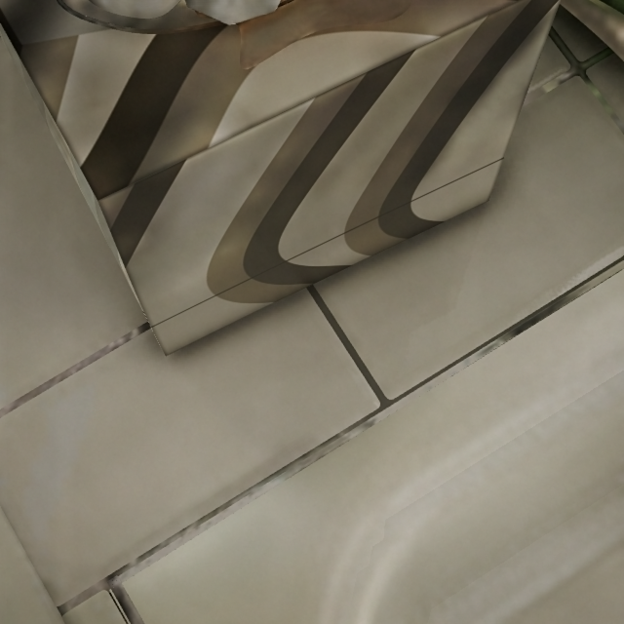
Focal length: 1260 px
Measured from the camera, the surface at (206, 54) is twenty-six centimetres away.
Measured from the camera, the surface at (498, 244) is thirty-nine centimetres away.
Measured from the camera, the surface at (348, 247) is thirty-seven centimetres away.
